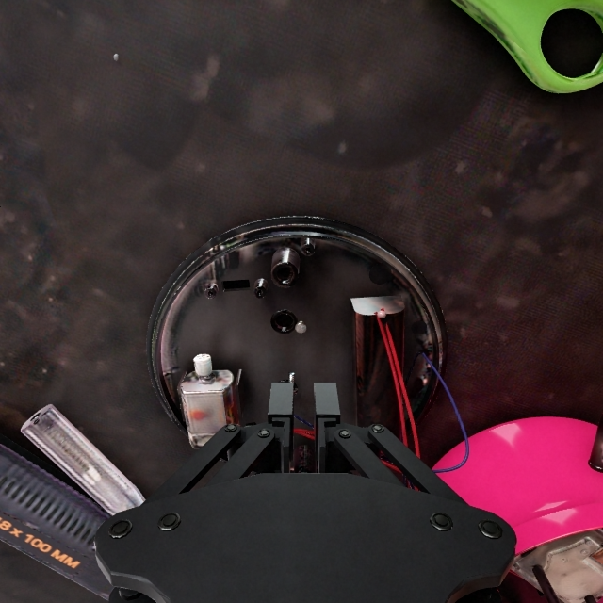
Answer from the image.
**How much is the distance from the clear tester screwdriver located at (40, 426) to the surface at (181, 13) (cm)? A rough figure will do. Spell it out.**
sixteen centimetres

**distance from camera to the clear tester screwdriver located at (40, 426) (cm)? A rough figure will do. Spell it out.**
eighteen centimetres

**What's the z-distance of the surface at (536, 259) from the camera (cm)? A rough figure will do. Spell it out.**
sixteen centimetres

